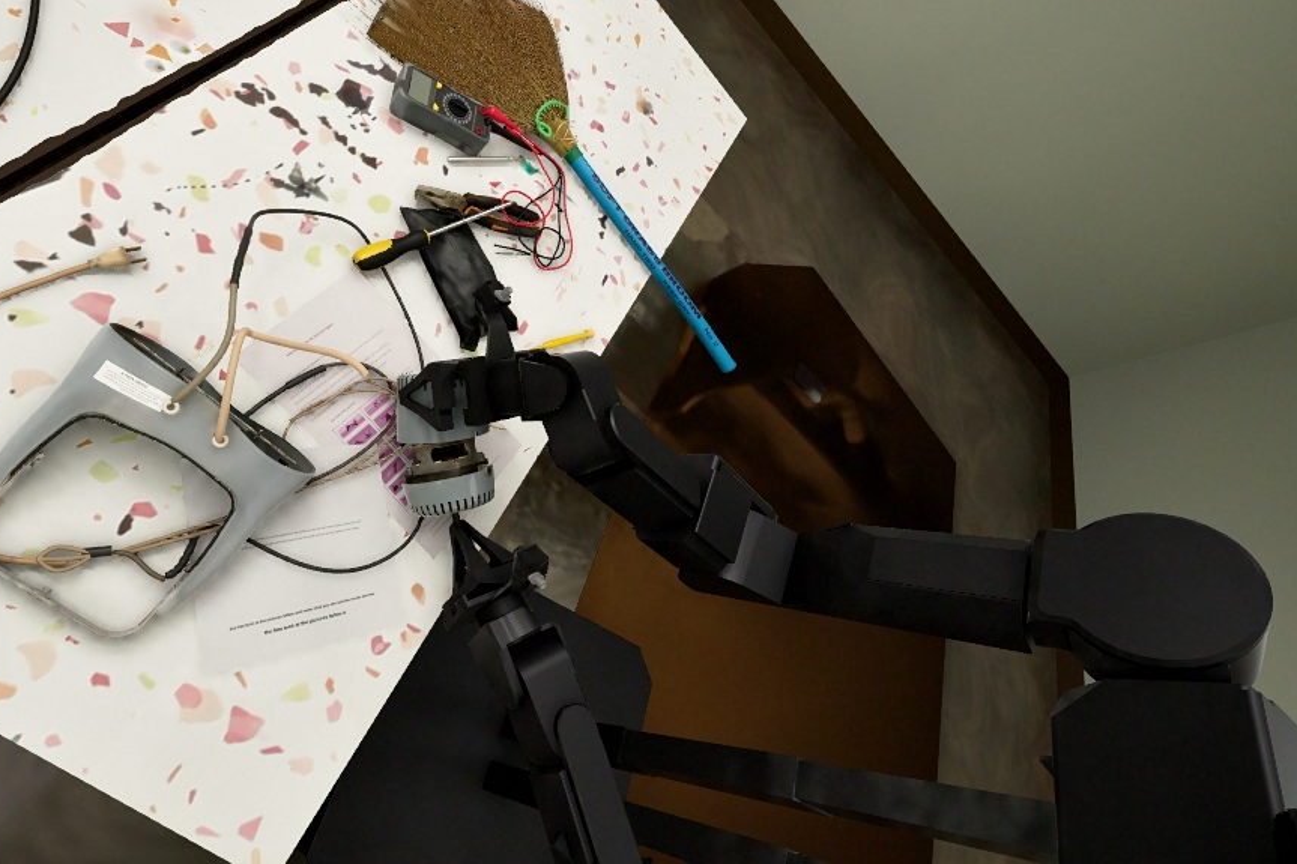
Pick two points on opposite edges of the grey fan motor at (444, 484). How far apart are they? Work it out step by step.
True size ≈ 9.7 cm
Opposite edges: (402, 489), (494, 479)
Size in the image = sqrt((494 - 402)^2 + (489 - 479)^2) = 93 px
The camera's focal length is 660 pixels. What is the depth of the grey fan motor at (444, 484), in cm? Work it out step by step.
Depth = focal length * true size / size in the image = 660 * 9.7 / 93 = 68.8 cm
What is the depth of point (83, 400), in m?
0.545
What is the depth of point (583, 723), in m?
0.624
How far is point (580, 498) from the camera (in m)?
1.823
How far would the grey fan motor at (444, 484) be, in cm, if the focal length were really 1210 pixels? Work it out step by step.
Depth = focal length * true size / size in the image = 1210 * 9.7 / 93 = 126.2 cm
